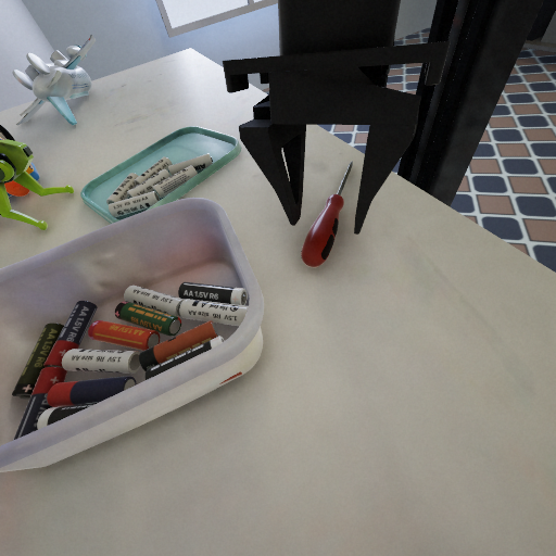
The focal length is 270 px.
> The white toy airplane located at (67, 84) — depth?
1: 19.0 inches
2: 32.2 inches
1
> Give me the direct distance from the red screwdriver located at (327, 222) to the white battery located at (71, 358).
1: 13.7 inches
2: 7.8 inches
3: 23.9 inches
2
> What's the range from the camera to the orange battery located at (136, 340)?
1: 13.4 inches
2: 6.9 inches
2
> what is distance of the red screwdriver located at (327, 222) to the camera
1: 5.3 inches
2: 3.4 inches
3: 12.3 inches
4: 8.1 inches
4
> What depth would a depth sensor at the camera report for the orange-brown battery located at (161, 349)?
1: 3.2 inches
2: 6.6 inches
2
